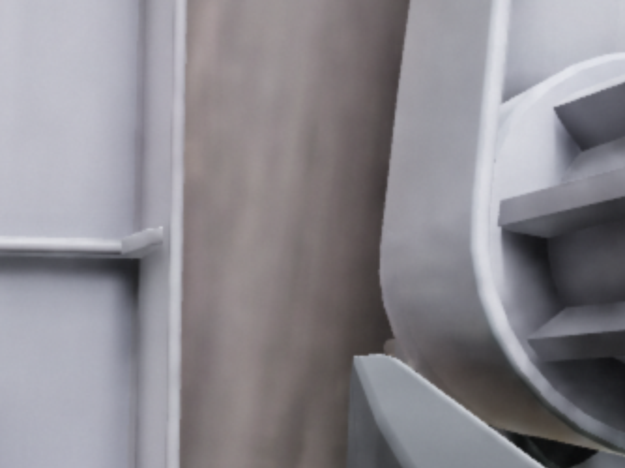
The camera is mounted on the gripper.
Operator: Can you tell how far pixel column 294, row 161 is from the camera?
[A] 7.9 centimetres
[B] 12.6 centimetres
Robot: B
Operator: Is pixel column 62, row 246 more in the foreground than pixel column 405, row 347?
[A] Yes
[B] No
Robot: B
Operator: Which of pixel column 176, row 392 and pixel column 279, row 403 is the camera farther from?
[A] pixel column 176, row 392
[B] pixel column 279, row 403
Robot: B
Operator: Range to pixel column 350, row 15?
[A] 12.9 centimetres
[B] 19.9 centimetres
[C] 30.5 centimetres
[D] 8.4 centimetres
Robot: A
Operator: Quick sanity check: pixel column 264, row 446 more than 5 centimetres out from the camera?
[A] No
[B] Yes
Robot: B
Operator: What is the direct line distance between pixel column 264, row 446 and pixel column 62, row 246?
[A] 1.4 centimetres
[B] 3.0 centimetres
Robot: B
